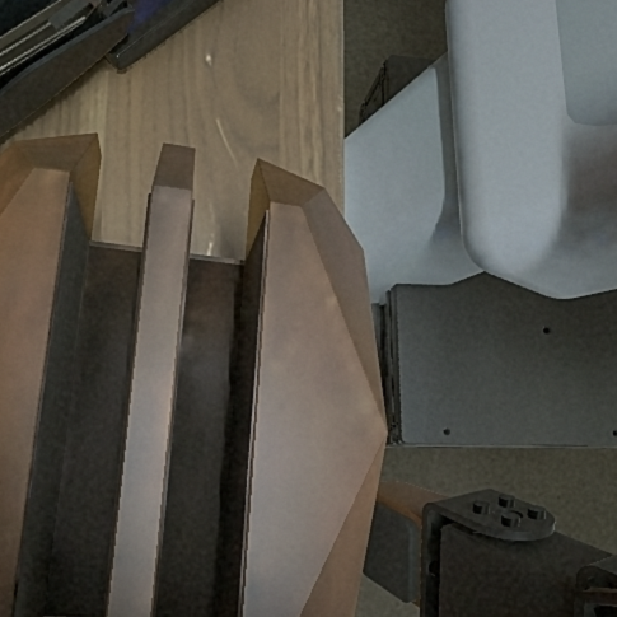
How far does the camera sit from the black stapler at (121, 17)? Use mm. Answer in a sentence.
Along the camera's viewing axis, the black stapler at (121, 17) is 253mm out.

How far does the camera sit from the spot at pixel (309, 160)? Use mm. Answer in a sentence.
Along the camera's viewing axis, the spot at pixel (309, 160) is 291mm out.

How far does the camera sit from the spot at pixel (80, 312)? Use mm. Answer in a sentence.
Along the camera's viewing axis, the spot at pixel (80, 312) is 183mm out.

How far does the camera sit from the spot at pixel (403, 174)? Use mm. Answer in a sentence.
Along the camera's viewing axis, the spot at pixel (403, 174) is 694mm out.

